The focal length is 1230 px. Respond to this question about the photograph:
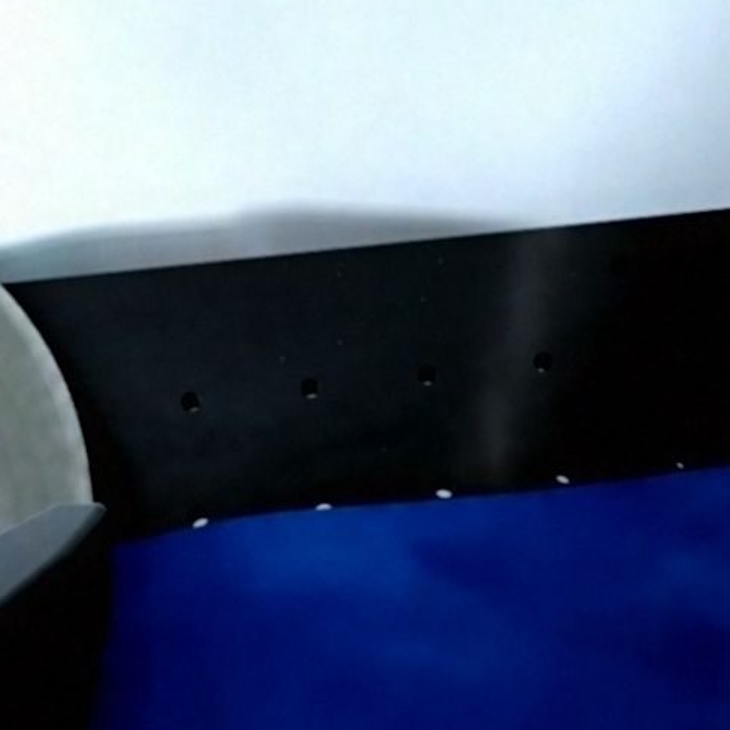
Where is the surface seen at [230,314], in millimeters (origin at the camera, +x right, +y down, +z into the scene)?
(-35, -13, 320)

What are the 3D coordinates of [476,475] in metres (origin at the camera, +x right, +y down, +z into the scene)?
(0.027, 0.027, 0.301)

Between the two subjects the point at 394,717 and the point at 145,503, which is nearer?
the point at 394,717

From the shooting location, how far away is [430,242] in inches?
12.90

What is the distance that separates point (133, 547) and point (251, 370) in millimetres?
53

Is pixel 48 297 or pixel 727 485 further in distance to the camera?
pixel 48 297

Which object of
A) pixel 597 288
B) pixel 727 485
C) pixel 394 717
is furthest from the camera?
pixel 597 288

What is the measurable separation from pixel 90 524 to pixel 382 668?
19.0cm

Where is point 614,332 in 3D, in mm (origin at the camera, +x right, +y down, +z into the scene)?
(65, -9, 316)

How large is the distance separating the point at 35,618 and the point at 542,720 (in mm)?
207

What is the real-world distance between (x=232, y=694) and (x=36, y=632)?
19.8cm

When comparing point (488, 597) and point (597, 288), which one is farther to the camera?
point (597, 288)

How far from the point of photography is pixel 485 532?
0.961 ft

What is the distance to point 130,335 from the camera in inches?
12.50

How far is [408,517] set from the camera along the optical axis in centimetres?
29.5

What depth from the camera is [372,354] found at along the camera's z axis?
1.032ft

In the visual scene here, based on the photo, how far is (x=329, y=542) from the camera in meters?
0.292

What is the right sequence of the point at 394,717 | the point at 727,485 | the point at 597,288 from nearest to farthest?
the point at 394,717 → the point at 727,485 → the point at 597,288

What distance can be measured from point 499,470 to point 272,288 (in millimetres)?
76

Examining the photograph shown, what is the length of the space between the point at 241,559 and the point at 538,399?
0.083 meters

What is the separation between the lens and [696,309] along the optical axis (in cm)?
31.9

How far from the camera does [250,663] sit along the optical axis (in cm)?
28.1

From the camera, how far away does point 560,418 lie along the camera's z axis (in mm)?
307
